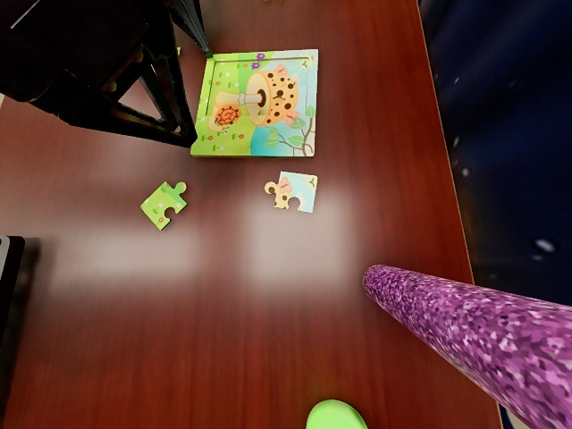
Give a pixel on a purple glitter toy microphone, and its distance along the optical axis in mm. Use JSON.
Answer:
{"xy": [515, 331], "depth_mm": 48}

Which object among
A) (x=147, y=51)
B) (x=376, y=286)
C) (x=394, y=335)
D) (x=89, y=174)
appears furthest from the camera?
(x=89, y=174)

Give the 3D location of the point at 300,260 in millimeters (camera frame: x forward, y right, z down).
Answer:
(169, 15, 47)

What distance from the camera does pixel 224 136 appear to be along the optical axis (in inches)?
7.73

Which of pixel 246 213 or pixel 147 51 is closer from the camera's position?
pixel 147 51

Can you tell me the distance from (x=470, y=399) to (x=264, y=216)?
0.769 feet

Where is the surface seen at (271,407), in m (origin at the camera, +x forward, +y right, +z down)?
(0.149, -0.013, 0.172)

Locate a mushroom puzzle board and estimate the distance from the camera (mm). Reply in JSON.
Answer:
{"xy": [232, 71], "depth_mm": 215}

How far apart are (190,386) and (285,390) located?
0.295 feet

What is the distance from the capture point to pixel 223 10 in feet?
0.789

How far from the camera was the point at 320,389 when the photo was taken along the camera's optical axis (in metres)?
0.148

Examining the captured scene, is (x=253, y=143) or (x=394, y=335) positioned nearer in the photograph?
(x=394, y=335)

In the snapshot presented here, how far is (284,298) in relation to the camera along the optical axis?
0.538ft

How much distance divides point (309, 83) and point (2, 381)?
46.4cm

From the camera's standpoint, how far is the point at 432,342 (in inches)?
2.98

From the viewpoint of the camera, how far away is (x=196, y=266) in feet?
0.582

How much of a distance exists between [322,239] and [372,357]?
111 mm

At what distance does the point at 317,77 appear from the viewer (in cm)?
20.6

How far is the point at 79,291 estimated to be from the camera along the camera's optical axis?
0.604ft
